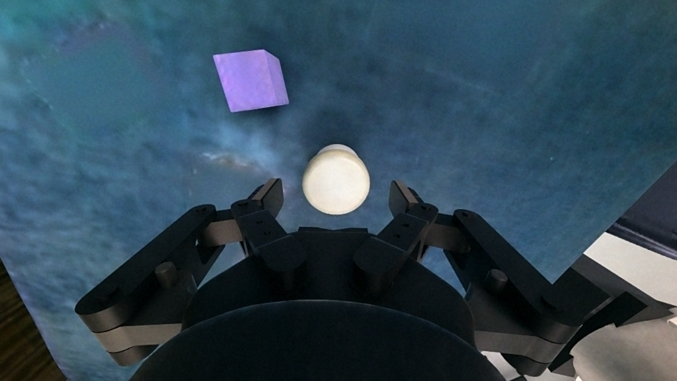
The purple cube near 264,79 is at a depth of 14 cm.
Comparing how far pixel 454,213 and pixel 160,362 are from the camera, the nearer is pixel 160,362.
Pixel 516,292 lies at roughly 6 cm from the camera.
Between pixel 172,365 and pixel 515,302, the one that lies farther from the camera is pixel 515,302.
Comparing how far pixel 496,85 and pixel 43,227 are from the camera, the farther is pixel 43,227.
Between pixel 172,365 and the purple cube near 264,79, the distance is 16 cm.
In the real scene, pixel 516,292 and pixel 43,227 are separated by 44 cm, point to point.
